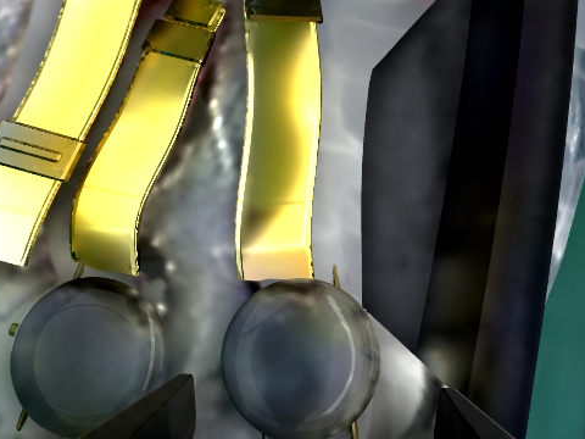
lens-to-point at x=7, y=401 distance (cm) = 12.6
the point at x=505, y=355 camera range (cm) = 11.5
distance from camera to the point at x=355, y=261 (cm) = 12.7
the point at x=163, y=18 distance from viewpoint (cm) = 14.2
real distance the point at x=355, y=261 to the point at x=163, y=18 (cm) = 8.6
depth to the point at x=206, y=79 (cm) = 13.7
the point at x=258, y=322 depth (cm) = 12.2
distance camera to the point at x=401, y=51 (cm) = 14.6
